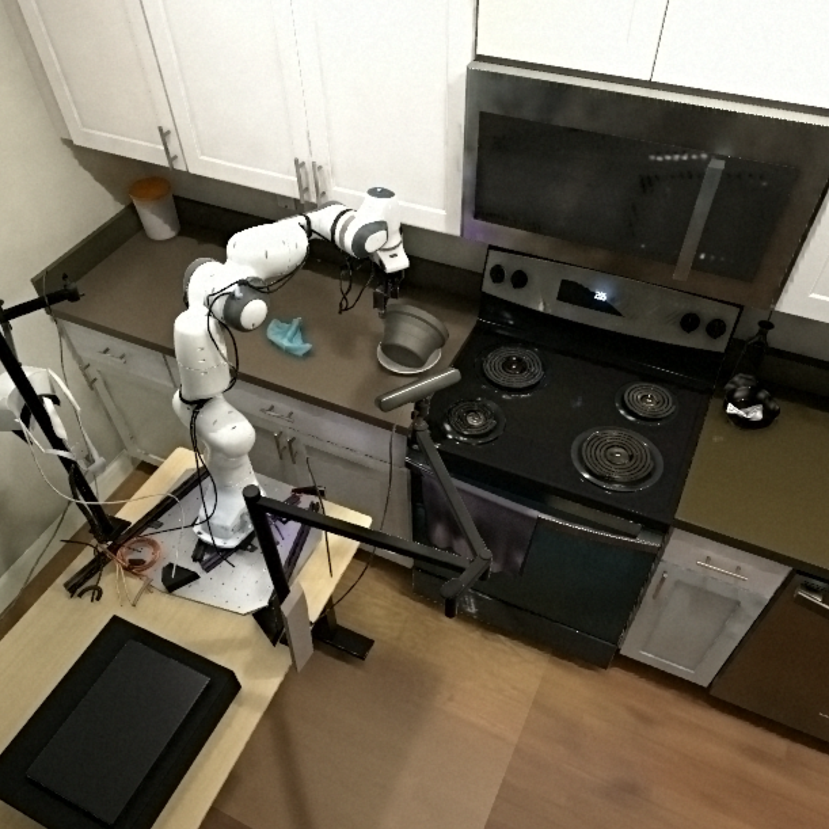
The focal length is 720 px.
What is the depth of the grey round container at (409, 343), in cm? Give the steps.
Actual span ≈ 18.3 cm
Opposite edges: (382, 322), (436, 349)
Span in pixels = √((436 − 382)² + (349 − 322)²) = 60 px
Distance from the camera = focal length × actual span ÷ span in pixels = 720 × 18.3 ÷ 60 = 219.6 cm
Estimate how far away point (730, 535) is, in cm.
181.1
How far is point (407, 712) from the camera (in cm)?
248.0
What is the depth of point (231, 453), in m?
1.681
